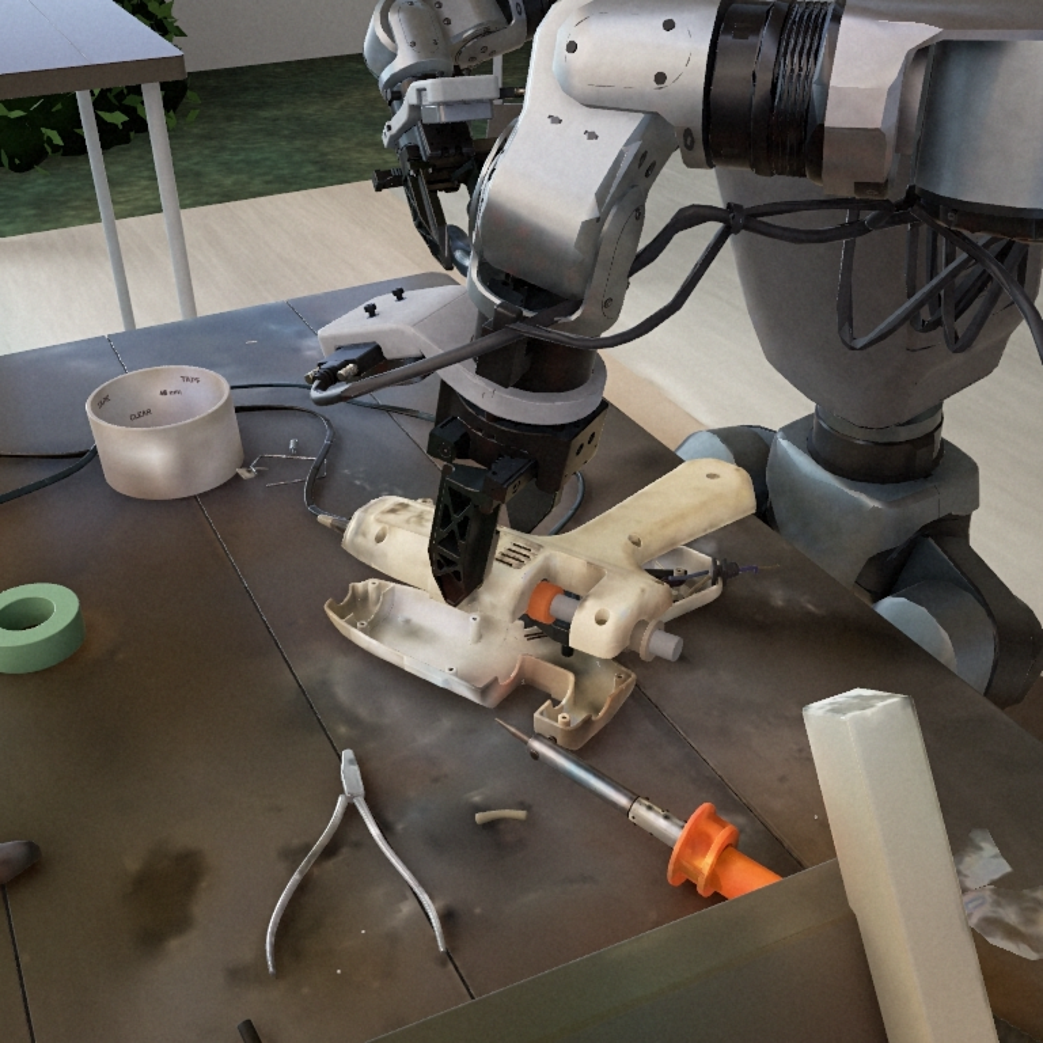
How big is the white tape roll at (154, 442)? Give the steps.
True span ≈ 8.4 cm
Edge pixels: (96, 446), (236, 418)
Span in the image = √((236 - 96)² + (446 - 418)²) = 143 px
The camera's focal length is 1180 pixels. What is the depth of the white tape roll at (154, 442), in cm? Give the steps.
Depth = focal length · true span / span in the image = 1180 · 8.4 / 143 = 69.3 cm
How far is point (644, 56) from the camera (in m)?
0.39
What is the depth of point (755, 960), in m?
0.32
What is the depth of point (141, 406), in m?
0.77
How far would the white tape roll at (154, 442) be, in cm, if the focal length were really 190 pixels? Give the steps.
Depth = focal length · true span / span in the image = 190 · 8.4 / 143 = 11.2 cm
